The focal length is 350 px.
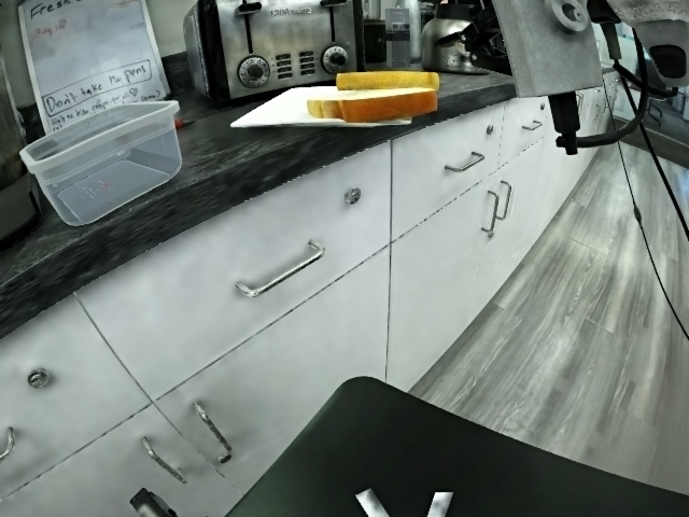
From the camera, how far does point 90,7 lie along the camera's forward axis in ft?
1.54

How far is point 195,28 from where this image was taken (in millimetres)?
429

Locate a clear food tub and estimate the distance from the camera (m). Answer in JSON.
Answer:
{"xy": [112, 140], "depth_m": 0.206}

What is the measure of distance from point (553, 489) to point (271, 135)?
0.39 m

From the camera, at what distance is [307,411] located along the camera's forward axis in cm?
57.7

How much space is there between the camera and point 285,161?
328 millimetres

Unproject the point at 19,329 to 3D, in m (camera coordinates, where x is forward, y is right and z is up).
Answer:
(0.199, -0.264, -0.057)

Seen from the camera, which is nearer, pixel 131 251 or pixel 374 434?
pixel 374 434

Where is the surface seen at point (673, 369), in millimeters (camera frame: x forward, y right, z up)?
(905, 1277, -433)

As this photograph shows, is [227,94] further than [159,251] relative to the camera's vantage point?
Yes

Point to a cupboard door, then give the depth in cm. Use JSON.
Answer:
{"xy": [507, 229], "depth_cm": 100.7}

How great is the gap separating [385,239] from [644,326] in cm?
136.5

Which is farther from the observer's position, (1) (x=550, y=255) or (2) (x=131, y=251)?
(1) (x=550, y=255)

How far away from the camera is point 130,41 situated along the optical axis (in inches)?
21.74

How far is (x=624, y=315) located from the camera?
1.17 m

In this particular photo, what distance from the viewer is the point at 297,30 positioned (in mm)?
468

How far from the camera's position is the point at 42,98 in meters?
0.46

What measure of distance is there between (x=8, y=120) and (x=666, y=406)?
5.997 ft

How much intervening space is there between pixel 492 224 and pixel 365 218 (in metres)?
0.45
